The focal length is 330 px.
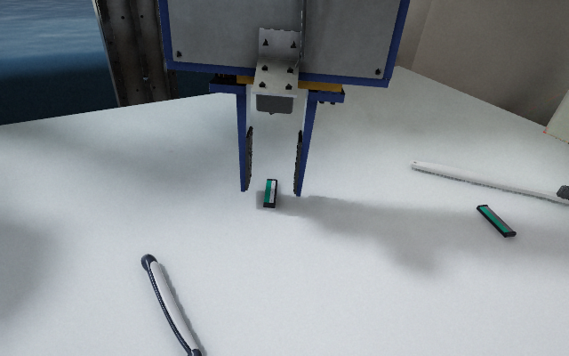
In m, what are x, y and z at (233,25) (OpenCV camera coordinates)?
(-0.032, -0.097, 0.207)

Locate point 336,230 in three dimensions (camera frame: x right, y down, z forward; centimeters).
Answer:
(4.4, 4.5, 27.4)

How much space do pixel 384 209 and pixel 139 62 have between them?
0.698 m

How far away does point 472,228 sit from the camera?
29.0 centimetres

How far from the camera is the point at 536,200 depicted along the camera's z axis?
33.0 cm

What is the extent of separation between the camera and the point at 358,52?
21.2 centimetres

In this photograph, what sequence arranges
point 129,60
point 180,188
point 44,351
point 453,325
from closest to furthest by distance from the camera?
point 44,351 → point 453,325 → point 180,188 → point 129,60

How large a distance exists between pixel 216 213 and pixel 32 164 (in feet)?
0.640

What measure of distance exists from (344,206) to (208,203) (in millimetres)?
124

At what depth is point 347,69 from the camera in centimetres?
21.8

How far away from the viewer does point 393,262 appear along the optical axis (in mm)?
252

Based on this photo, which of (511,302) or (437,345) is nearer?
(437,345)

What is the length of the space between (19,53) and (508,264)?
144.1 centimetres

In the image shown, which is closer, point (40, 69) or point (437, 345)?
point (437, 345)

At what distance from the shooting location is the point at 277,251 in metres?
0.252

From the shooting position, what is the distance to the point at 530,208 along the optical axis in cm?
31.9

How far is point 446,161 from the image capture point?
0.379 m
